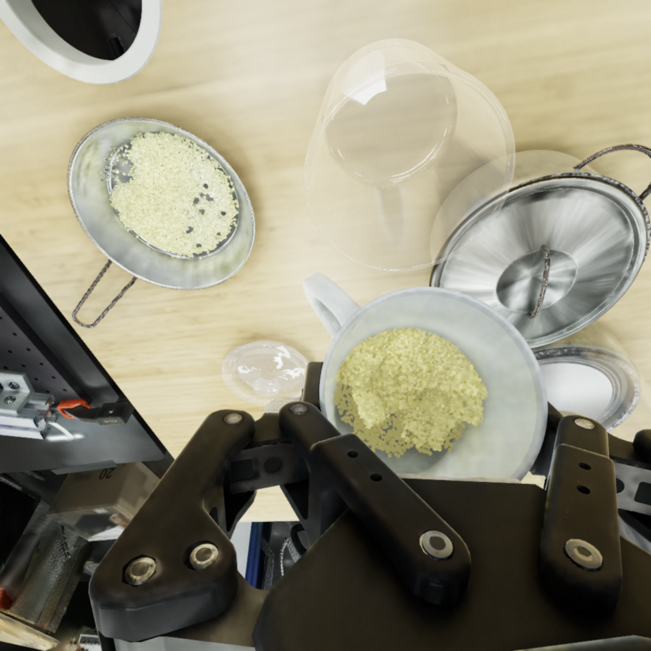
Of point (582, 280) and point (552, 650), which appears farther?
point (582, 280)

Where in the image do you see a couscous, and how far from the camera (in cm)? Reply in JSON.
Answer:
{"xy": [211, 219], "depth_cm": 28.5}

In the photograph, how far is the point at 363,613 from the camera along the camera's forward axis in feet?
0.206

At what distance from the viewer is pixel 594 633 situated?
0.061 metres

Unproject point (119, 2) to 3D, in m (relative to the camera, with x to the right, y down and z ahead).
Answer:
(-0.414, -0.650, 0.798)

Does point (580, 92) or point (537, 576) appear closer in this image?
point (537, 576)

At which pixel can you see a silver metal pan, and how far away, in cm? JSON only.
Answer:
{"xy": [97, 225], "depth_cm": 27.7}

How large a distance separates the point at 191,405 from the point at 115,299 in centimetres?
16.8

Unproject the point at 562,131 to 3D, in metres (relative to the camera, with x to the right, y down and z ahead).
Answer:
(0.144, -0.118, 0.241)

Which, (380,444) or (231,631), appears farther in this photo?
(380,444)

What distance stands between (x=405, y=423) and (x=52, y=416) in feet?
1.800

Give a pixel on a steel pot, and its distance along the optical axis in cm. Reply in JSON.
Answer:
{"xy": [541, 164], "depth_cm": 22.1}

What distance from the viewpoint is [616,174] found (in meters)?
0.257

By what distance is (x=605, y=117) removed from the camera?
235 millimetres

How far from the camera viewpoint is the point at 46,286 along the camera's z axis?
0.338 meters

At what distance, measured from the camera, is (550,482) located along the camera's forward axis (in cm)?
8.7

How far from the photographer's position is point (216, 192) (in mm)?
272

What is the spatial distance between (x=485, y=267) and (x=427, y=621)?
203 millimetres

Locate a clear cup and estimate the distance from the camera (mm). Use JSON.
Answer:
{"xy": [402, 175], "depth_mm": 254}

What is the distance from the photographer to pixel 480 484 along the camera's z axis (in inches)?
3.64

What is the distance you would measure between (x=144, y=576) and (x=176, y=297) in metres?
0.299
